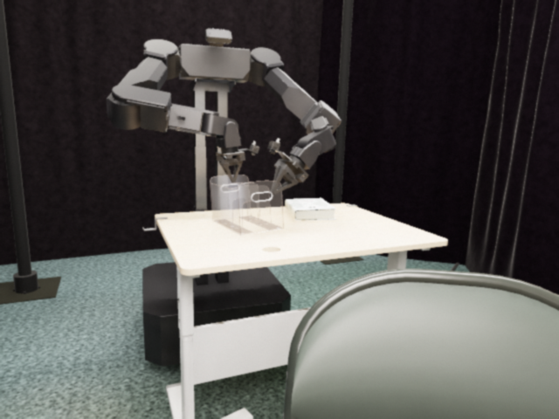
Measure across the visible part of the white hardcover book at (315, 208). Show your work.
Real span ≈ 18.0 cm
Edges: (288, 209), (336, 208)
Span in the image = √((336 - 288)² + (209 - 208)²) = 48 px
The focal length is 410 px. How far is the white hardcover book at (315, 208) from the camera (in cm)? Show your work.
Distance from the camera = focal length · real span / span in the image = 410 · 18.0 / 48 = 153.8 cm
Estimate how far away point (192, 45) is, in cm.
150.6
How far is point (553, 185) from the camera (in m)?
1.90
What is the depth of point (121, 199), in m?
2.94
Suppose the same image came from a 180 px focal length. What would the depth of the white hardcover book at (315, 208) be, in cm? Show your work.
Distance from the camera = focal length · real span / span in the image = 180 · 18.0 / 48 = 67.5 cm
